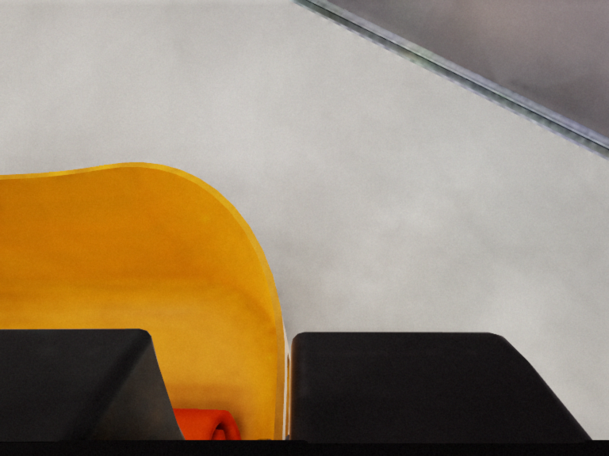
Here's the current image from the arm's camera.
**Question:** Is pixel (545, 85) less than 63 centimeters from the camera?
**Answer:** yes

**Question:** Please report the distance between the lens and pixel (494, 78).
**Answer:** Roughly 39.6 centimeters.

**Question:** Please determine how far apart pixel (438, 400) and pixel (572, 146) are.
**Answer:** Best guess: 35.2 centimeters.

